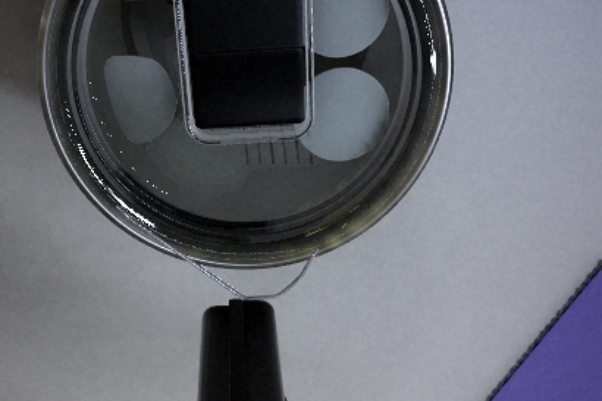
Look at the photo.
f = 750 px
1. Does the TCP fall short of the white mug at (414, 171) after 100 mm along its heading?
No
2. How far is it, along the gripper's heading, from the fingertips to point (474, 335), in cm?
15.8 cm
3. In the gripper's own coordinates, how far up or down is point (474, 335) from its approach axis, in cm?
9.7 cm down
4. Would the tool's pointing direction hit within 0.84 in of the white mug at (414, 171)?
No
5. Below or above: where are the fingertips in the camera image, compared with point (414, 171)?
Below
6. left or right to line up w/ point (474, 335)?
Right
